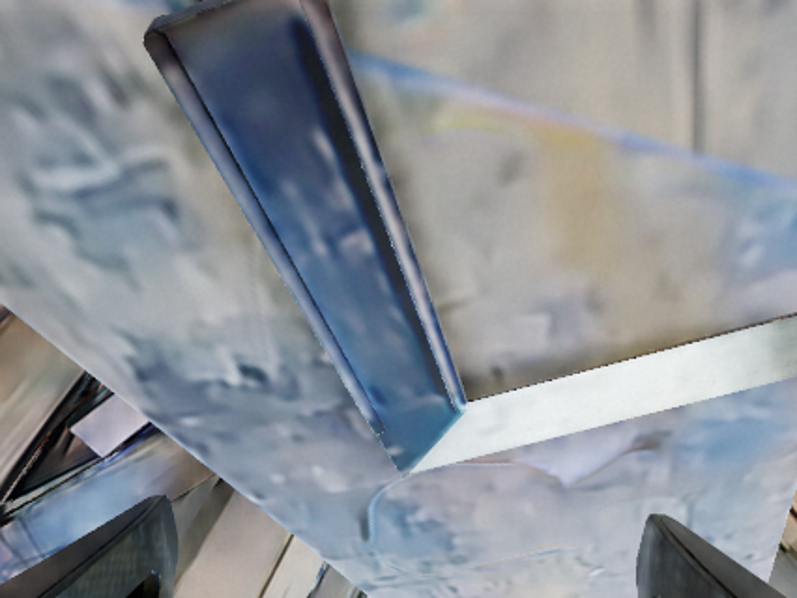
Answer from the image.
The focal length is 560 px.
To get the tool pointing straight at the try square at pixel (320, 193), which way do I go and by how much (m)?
Left: 0.014 meters; up: 0.054 meters
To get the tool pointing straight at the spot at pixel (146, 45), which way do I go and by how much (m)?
Left: 0.035 meters; up: 0.077 meters
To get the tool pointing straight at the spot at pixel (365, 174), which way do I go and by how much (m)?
Left: 0.007 meters; up: 0.058 meters
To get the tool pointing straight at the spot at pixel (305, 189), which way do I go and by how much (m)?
Left: 0.017 meters; up: 0.055 meters
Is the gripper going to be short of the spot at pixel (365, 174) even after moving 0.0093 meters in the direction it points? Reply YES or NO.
YES
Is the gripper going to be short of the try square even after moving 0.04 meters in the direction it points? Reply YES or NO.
NO
